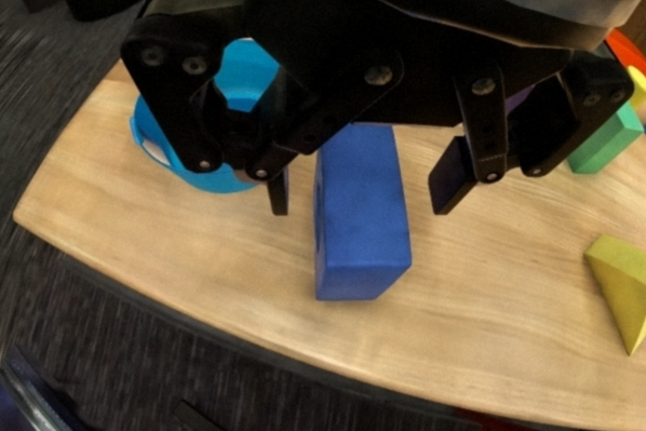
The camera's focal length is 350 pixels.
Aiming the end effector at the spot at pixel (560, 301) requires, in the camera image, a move down.
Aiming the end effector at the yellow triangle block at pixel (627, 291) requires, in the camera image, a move down.
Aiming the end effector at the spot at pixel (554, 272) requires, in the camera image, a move down.
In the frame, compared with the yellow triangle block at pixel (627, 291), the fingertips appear higher.
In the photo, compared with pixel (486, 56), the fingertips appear lower.
